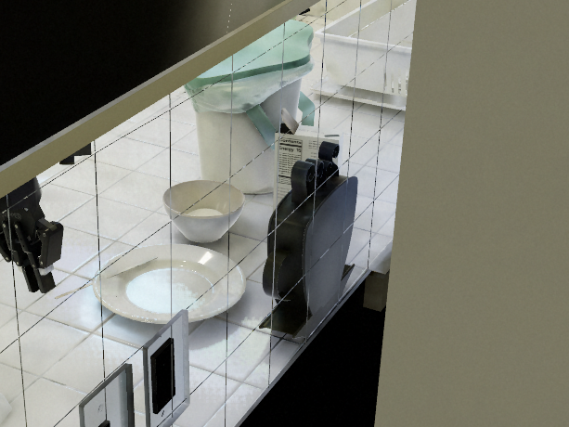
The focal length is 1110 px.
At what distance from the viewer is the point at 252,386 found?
1363 millimetres

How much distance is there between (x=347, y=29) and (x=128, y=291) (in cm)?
95.4

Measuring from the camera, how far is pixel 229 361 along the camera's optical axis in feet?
4.62

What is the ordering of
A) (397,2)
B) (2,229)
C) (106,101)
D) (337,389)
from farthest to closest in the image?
(397,2) > (337,389) > (2,229) > (106,101)

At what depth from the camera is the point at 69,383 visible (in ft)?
4.44

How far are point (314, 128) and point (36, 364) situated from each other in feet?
1.80

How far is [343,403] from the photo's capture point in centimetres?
176.9

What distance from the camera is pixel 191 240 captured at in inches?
66.31

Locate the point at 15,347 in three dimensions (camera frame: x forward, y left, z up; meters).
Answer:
(1.416, 0.346, -0.172)

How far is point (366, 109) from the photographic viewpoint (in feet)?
7.17

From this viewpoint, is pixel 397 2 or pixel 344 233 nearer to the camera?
pixel 344 233

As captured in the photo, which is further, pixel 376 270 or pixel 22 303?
pixel 376 270

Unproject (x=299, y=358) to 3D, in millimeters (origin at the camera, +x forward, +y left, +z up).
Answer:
(1442, -19, -190)

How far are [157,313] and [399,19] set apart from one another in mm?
1095

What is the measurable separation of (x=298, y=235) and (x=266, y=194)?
0.47m

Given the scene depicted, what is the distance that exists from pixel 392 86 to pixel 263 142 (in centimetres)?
50.9

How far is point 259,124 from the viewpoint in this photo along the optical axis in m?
1.73

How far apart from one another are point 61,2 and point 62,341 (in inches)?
28.96

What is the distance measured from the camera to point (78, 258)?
5.327 ft

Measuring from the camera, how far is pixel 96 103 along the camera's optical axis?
85.1cm

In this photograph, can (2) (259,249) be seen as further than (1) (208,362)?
Yes

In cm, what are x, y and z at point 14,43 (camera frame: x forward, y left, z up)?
(74.4, 18.2, 11.5)

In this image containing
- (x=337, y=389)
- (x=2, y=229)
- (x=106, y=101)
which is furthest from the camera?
(x=337, y=389)
